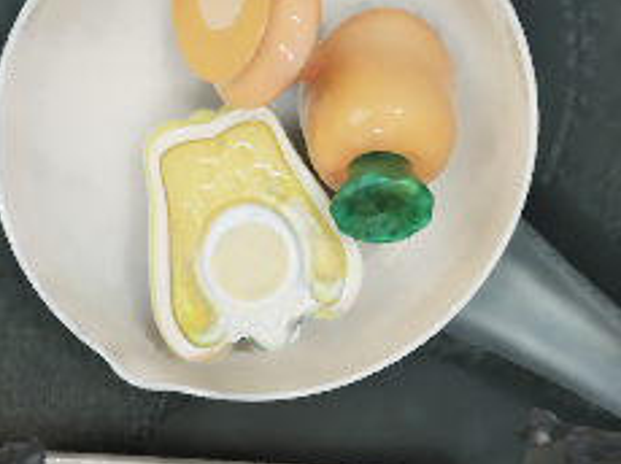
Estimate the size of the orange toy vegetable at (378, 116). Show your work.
Physical span ≈ 5.2 cm
Edges: (378, 8), (378, 242)
Span in the image = 242 − 8 = 234 px
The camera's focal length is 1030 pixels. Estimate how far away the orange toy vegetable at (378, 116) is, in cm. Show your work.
Depth = focal length × physical span / span in the image = 1030 × 5.2 / 234 = 22.9 cm
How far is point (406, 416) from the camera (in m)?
0.291
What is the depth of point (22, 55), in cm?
21.6
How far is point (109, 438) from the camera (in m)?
0.285
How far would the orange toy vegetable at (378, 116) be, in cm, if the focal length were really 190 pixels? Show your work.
Depth = focal length × physical span / span in the image = 190 × 5.2 / 234 = 4.2 cm
